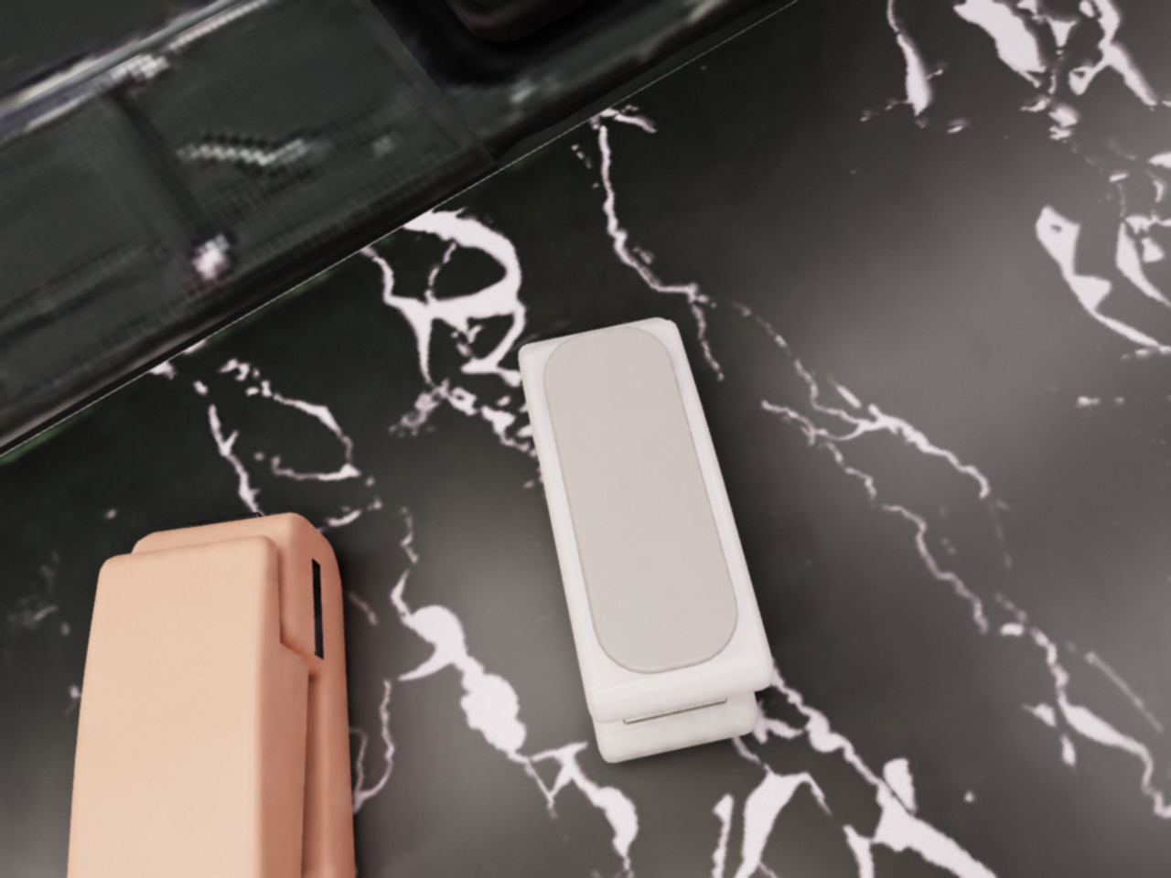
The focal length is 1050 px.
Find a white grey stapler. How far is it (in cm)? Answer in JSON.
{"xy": [667, 603], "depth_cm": 13.4}
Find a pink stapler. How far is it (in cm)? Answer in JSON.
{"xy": [188, 661], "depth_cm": 13.7}
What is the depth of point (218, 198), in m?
0.220
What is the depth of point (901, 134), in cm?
21.2
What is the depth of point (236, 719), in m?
0.133
